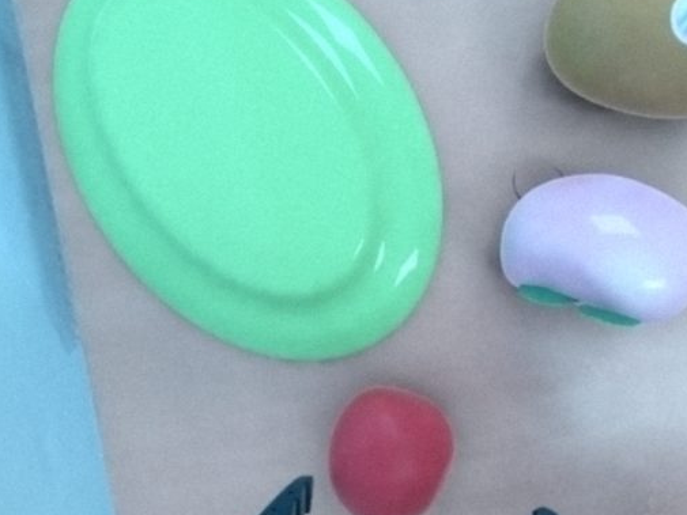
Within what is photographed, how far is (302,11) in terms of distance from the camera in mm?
184

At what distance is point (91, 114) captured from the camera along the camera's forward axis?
0.664 feet

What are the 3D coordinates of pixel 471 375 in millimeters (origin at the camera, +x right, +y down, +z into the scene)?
(59, 53, 195)

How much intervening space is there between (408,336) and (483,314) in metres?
0.04

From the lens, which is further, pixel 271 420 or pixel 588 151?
pixel 271 420

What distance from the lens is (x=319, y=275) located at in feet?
0.61

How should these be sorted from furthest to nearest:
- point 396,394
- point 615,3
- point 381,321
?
1. point 381,321
2. point 396,394
3. point 615,3

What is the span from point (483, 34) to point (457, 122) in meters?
0.04

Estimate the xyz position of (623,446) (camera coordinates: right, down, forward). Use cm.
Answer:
(12.4, 8.2, 18.8)

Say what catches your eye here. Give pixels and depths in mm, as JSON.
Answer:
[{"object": "brown kiwi", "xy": [625, 10], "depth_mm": 125}, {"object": "green plate", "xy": [255, 174], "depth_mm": 186}, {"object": "light pink peach", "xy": [584, 249], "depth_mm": 135}, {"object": "red tomato", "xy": [373, 440], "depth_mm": 158}]

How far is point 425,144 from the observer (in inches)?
7.31

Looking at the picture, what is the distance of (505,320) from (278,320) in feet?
0.34

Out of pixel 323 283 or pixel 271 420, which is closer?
pixel 323 283

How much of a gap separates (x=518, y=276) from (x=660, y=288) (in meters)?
0.04

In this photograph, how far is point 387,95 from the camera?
18.3 centimetres

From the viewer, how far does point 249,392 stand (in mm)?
213

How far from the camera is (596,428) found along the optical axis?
189 mm

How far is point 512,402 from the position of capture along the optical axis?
0.19 m
